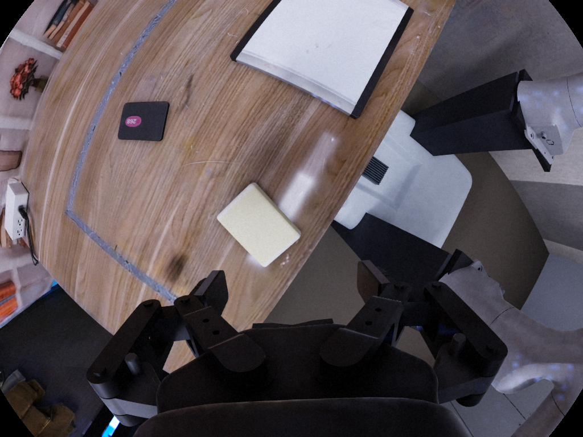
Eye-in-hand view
I'm wondering whether the pale yellow sponge @ 265,241 is less wide than 5 cm. Answer yes or no. No
How far apart, point to point, are the pale yellow sponge @ 265,241 and the thin black rectangular block @ 146,121? Roughly is fine. 27 cm
Along the viewing direction, how far away is the thin black rectangular block @ 146,121? Roughly is fine. 30 cm
